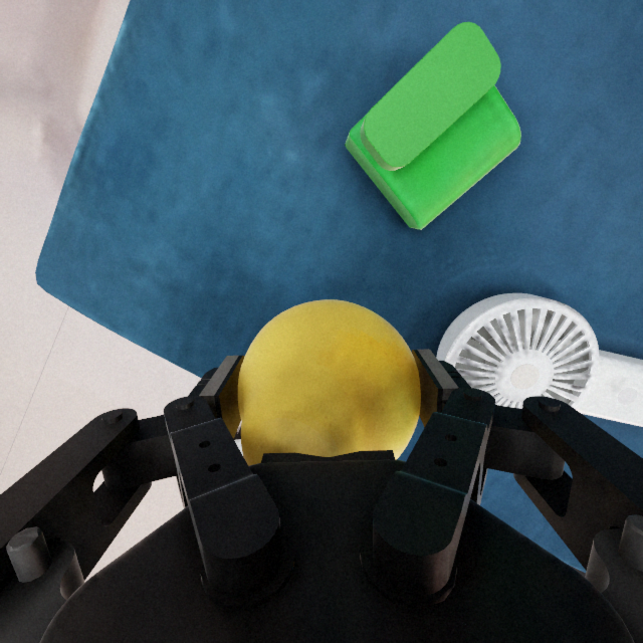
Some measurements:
<question>In terms of distance from the camera, by what margin does pixel 40,258 exceed the green block at pixel 435,146? Use mm.</question>
<answer>54</answer>
<question>Can you tell me which is farther away, pixel 282,604 or pixel 320,29?</question>
<answer>pixel 320,29</answer>
<question>If you measured from the camera, would pixel 573,265 or pixel 342,28 be closer?</question>
<answer>pixel 342,28</answer>
<question>Quick sanity check: pixel 257,267 more than 160 mm out from the camera?</question>
<answer>yep</answer>
<question>Please report the distance between the lens and pixel 539,294. Use mm.</question>
<answer>229</answer>
<question>Can you estimate how far pixel 257,267 is from the green block at pixel 435,146? Use mm.</question>
<answer>121</answer>
